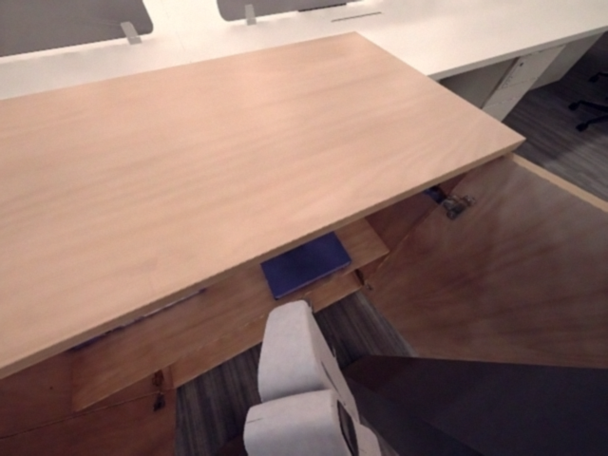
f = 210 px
[INFO] the point at (308, 280) distance from lens: 0.554m
[INFO] the point at (225, 169) observed depth: 0.248m
[INFO] camera-to-point at (503, 300) distance: 0.421m
[INFO] the point at (471, 359) distance from viewpoint: 0.607m
[INFO] depth to the point at (228, 228): 0.207m
[INFO] distance from camera to the point at (68, 314): 0.166m
[INFO] the point at (56, 98) distance from lens: 0.321m
